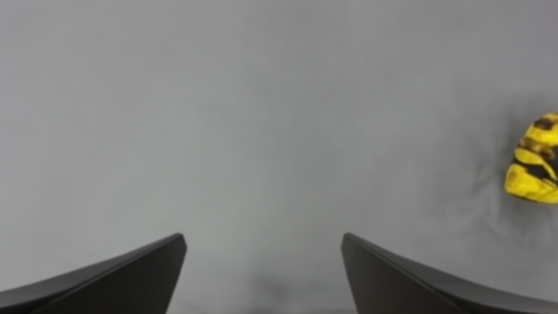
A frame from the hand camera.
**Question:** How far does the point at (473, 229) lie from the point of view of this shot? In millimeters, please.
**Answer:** 430

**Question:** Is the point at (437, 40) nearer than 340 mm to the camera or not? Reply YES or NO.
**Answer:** NO

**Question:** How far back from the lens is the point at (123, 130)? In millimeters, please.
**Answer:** 401

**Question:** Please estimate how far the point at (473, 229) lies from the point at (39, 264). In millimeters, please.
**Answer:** 629

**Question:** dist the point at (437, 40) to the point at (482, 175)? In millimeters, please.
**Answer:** 260

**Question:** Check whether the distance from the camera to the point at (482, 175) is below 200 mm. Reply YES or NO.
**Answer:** NO

